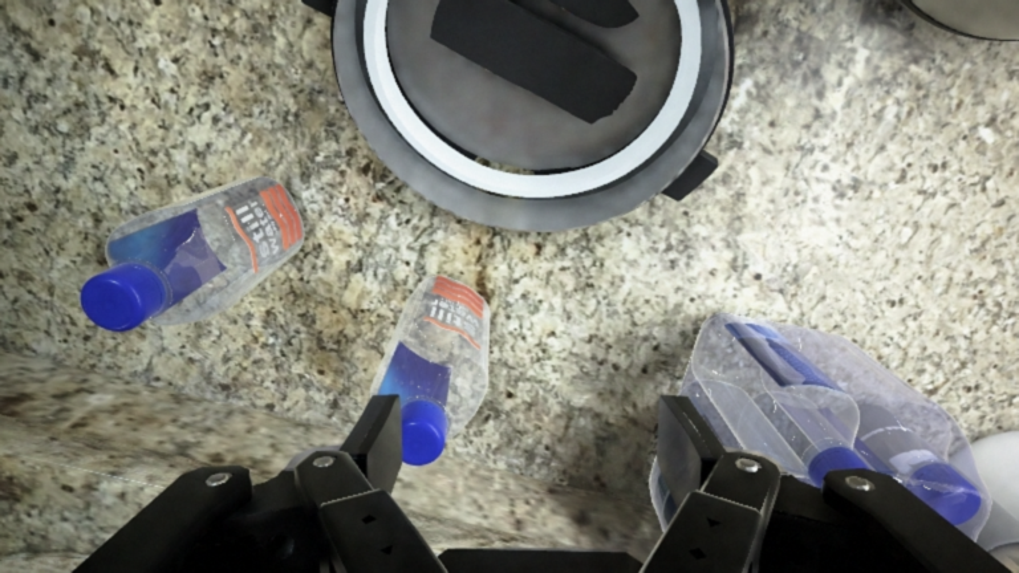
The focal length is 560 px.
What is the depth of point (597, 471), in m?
0.515
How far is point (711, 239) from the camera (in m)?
0.440
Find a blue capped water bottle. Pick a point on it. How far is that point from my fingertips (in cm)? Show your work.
Where the fingertips would meet: pixel (526, 417), depth: about 16.8 cm
Blue capped water bottle: pixel (453, 377), depth: about 32.1 cm
Ahead = object depth - fingertip depth = 32.1 - 16.8 = 15.3 cm
Right of the fingertips: about -3.8 cm
Down from the fingertips: about 1.3 cm
Straight-line distance = sqrt(ahead^2 + right^2 + down^2) = sqrt(15.3^2 + (-3.8)^2 + 1.3^2) = 15.8 cm
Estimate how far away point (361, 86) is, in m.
0.358
